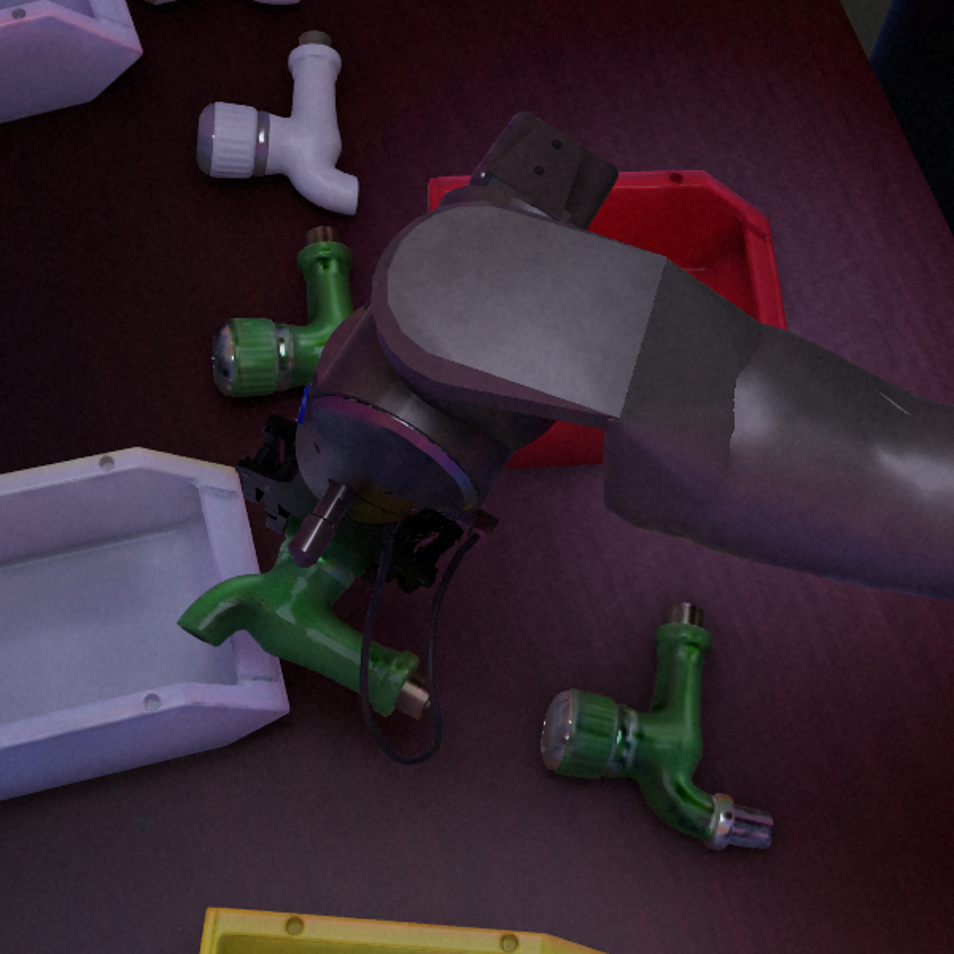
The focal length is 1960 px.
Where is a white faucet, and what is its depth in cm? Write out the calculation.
Location: (315, 116)
Edges: (197, 140), (336, 121)
Apparent size = √((336 - 197)² + (140 - 121)²) = 140 px
Real size ≈ 7.3 cm
Depth = focal length · real size / apparent size = 1960 · 7.3 / 140 = 102.2 cm
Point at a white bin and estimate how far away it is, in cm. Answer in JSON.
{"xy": [21, 18], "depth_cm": 97.4}
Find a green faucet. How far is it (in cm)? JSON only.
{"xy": [616, 741], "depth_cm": 88.6}
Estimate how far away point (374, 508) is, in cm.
67.2
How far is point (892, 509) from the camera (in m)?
0.56
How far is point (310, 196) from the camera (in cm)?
101.3
